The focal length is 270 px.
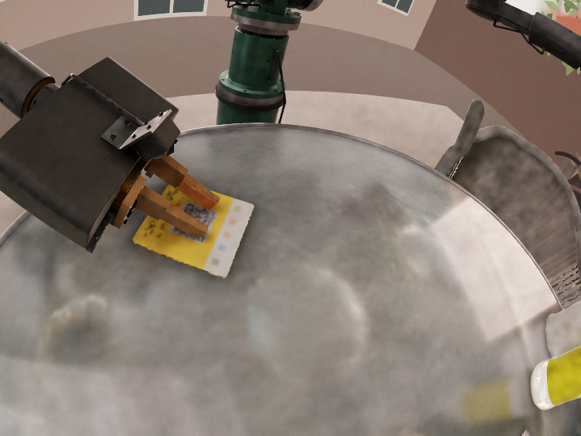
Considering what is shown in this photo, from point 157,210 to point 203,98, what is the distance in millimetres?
1807

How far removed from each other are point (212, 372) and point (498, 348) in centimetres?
28.3

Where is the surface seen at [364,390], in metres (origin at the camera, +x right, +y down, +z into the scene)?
(0.054, 0.126, 0.164)

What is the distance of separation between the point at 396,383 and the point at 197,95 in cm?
197.2

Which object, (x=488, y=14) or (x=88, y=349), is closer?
(x=88, y=349)

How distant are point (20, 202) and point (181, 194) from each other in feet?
0.467

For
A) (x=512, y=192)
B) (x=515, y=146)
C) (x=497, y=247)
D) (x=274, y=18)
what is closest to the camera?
(x=497, y=247)

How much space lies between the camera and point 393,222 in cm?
28.0

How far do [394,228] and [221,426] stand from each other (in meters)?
0.243

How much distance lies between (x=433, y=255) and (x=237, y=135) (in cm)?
26.6

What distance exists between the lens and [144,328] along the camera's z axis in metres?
0.157

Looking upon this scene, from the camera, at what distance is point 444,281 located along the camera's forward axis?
0.804ft

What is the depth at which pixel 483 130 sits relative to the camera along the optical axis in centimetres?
57.5

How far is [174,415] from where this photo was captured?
0.127 m

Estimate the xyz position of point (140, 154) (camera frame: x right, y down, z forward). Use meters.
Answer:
(-0.098, -0.042, 0.153)

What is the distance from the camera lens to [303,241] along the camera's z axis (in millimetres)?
236

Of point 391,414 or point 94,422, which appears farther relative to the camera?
point 391,414

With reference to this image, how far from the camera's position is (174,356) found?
0.151m

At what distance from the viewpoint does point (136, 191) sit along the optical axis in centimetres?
15.6

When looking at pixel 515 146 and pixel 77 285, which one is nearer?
pixel 77 285

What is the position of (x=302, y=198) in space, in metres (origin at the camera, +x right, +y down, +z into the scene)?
(0.012, -0.019, 0.269)

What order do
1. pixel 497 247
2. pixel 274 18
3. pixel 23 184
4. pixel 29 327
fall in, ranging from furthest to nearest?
pixel 274 18 > pixel 497 247 > pixel 29 327 > pixel 23 184

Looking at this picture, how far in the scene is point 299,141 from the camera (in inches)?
13.07
